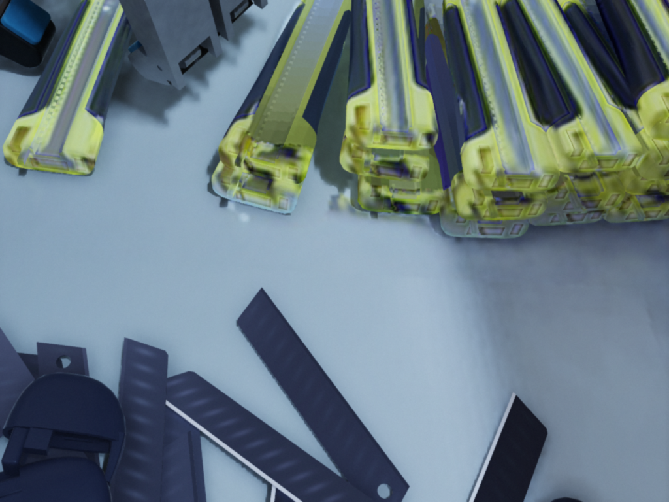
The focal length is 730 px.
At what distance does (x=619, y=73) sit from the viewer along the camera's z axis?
33.3 centimetres

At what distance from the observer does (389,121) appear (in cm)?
30.6

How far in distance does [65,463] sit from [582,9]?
307mm

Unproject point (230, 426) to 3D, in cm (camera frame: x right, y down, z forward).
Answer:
(-3.6, 6.2, 25.7)

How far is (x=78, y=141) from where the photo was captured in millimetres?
315

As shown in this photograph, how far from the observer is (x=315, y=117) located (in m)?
0.319

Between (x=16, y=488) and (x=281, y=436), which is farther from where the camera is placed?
(x=281, y=436)

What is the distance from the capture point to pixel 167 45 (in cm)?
28.7

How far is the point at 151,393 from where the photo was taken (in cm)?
25.9

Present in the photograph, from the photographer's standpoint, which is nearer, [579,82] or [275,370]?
[275,370]

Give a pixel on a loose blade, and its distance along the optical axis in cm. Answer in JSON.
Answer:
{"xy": [504, 457], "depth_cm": 26.4}

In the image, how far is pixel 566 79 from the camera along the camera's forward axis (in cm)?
33.4

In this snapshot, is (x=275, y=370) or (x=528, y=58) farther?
(x=528, y=58)

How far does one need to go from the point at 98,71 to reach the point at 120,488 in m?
0.195

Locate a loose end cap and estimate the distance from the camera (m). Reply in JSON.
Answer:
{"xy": [29, 429], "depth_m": 0.233}

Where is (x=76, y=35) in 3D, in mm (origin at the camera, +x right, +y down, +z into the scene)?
(-125, -105, 356)

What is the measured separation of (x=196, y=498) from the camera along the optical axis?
0.242 meters

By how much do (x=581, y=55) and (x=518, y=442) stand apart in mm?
180

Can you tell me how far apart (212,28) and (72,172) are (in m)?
0.089
